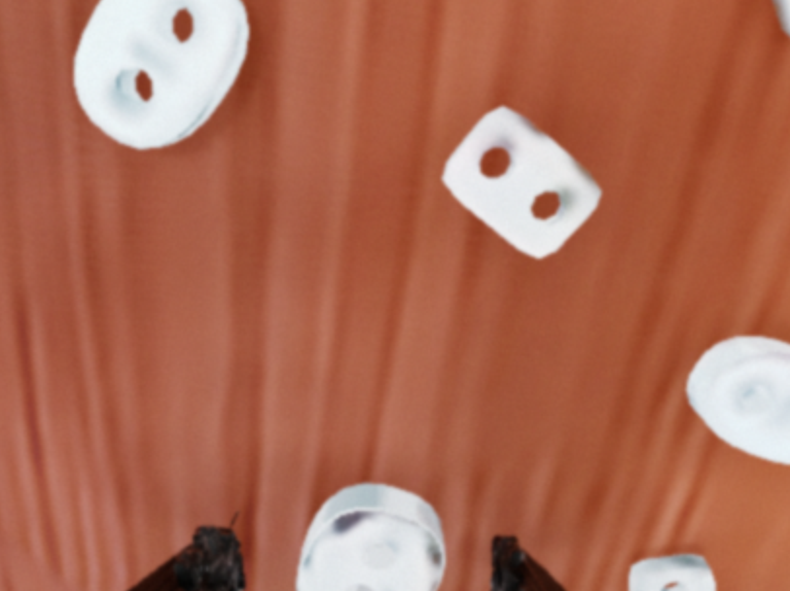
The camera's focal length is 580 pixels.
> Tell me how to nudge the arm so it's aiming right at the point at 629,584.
4.4 centimetres right, then 0.7 centimetres down
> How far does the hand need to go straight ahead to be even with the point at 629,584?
Roughly 0.5 centimetres
